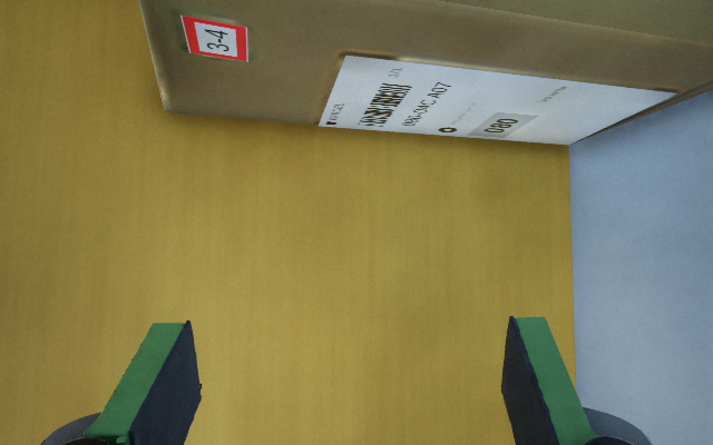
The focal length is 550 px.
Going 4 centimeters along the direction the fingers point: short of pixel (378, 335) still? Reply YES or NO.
YES

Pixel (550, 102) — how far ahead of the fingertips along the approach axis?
The forward offset of pixel (550, 102) from the gripper's fingertips along the gripper's axis is 9.9 centimeters.

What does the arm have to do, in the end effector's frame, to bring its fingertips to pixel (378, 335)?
In the end effector's own frame, reaching pixel (378, 335) takes a move of 1.2 centimeters to the right, 5.9 centimeters down and 9.3 centimeters forward.

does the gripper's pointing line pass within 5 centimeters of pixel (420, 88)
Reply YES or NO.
NO

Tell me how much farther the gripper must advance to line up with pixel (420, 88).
The approach-axis offset between the TCP and pixel (420, 88) is 8.9 centimeters.

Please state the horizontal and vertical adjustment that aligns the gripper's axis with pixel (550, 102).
For the TCP to aim directly at pixel (550, 102), the required in-plane correction is 8.1 centimeters to the right and 4.7 centimeters up.

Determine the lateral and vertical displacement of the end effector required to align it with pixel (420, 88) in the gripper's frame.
Aligning the claw with pixel (420, 88) in the gripper's frame takes 2.6 centimeters to the right and 5.4 centimeters up.

